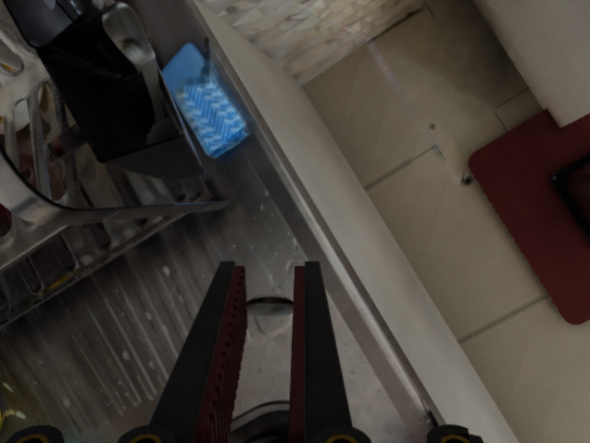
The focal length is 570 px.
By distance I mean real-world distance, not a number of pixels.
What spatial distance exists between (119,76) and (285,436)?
496mm

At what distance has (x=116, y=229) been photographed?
58.7cm

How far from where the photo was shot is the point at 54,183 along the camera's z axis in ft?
1.975

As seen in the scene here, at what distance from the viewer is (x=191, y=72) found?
576mm

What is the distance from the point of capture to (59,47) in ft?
1.199

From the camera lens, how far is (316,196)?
2.593 ft

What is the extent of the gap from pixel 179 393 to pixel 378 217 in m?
1.207

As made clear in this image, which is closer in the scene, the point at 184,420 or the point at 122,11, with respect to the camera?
the point at 184,420

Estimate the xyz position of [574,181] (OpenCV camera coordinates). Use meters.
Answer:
(0.585, -0.084, 1.181)

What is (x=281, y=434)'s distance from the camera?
72.3 centimetres

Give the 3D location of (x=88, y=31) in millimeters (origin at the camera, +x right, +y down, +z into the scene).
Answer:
(-130, -120, 360)

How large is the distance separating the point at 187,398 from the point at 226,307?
1.44 inches

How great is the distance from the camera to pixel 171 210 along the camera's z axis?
0.462 m

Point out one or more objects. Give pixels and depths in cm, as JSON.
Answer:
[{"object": "metal utensil", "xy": [119, 30], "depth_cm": 27.1}, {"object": "rack", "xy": [81, 63], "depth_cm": 39.1}]

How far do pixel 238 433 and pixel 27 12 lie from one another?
549mm

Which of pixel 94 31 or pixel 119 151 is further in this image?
pixel 119 151

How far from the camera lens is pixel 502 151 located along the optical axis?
1.334 meters

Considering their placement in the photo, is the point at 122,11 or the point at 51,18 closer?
the point at 122,11
